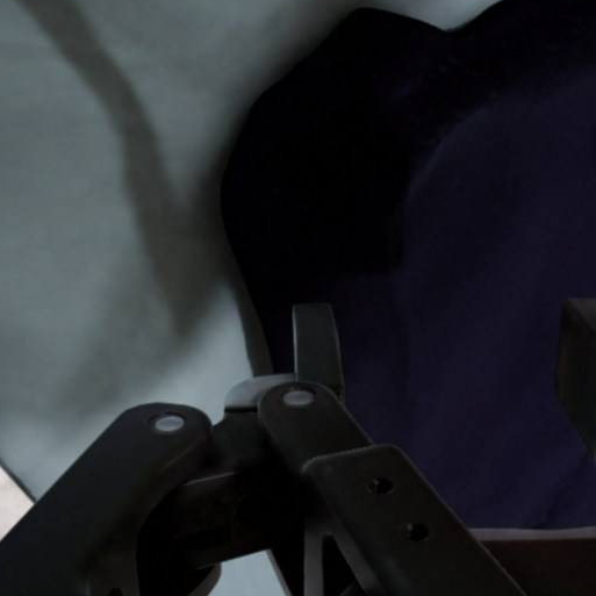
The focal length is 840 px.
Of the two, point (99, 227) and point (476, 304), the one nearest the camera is point (99, 227).
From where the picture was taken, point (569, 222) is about 10.3 inches away.
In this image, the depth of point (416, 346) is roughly 8.9 inches.
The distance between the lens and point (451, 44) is 8.7 inches.
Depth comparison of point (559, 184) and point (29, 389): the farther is point (559, 184).
